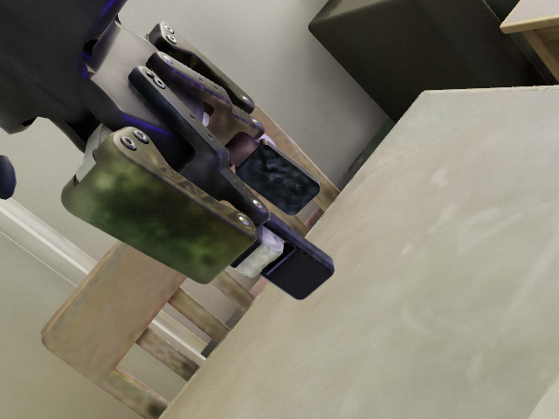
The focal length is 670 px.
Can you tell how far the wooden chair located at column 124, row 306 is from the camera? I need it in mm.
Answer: 884 millimetres
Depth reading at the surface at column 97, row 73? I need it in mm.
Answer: 229 millimetres
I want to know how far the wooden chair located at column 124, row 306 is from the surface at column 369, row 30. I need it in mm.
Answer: 1383 millimetres
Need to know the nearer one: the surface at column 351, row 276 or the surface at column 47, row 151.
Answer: the surface at column 351, row 276
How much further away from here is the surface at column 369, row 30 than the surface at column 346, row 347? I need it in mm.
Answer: 1393 millimetres
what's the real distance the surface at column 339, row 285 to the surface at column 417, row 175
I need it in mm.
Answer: 149 millimetres
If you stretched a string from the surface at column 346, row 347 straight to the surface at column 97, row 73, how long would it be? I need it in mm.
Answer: 433 millimetres
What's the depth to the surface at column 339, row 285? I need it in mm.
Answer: 689 millimetres
